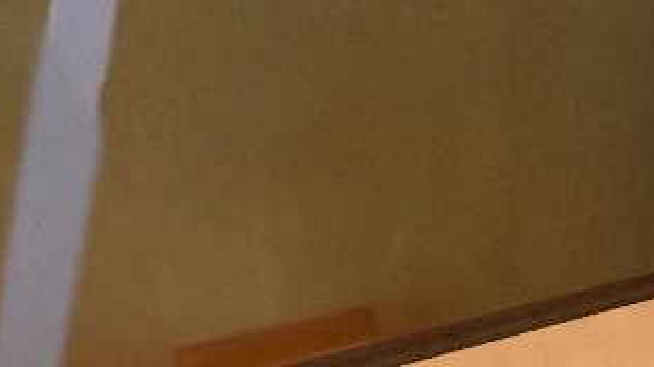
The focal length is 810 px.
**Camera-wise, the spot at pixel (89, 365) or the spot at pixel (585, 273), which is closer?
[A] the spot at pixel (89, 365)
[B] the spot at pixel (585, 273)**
[A]

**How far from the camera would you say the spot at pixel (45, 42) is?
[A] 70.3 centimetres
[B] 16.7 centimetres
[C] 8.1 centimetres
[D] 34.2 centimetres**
[D]

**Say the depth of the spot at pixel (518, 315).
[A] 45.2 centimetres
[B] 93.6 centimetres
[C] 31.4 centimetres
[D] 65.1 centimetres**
[A]

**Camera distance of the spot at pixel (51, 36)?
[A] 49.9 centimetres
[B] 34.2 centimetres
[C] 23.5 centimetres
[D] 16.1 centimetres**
[B]

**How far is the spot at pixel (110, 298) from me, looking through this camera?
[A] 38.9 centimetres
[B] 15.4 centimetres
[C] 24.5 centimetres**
[A]

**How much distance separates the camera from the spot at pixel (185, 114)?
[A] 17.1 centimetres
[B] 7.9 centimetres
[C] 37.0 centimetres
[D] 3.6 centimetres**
[C]

